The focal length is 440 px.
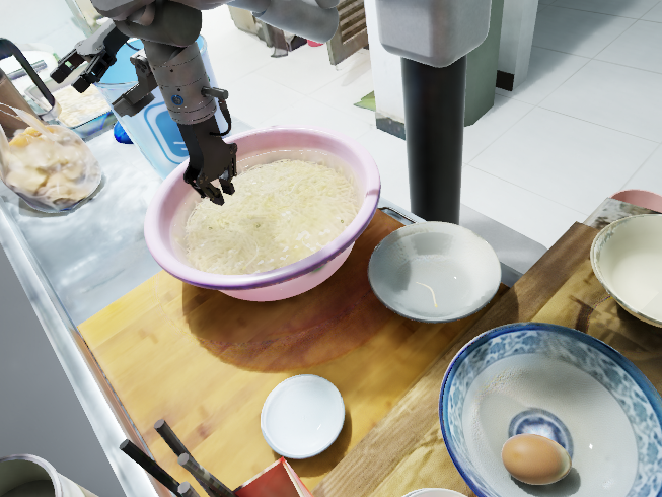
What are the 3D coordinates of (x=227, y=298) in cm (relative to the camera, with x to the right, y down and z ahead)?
(-15.6, 7.6, 67.2)

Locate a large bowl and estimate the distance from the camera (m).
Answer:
[465,259], 0.604 m

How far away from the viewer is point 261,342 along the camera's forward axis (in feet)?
1.997

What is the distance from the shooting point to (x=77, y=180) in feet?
3.105

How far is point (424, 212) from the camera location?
3.571ft

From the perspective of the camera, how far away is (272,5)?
2.756 feet

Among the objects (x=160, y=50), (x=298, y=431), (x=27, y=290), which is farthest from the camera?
(x=27, y=290)

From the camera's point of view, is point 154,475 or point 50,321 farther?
point 50,321

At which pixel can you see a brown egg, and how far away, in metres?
[541,456], 0.389 metres

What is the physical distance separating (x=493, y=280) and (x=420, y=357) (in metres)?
0.134

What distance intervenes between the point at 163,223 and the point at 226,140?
18.7cm

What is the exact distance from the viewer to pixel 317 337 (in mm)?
597

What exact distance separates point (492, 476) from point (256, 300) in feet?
1.210

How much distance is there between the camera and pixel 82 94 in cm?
131.0

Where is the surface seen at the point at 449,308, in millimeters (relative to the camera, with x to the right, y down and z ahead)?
(158, 80, 574)

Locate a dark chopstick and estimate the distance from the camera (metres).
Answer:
(185,463), 0.247 metres

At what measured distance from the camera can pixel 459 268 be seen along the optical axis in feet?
2.002

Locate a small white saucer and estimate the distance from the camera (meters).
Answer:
(312,405), 0.527 meters

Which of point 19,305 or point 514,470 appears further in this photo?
point 19,305

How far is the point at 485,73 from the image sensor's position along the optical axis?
82.34 inches

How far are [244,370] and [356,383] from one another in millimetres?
150
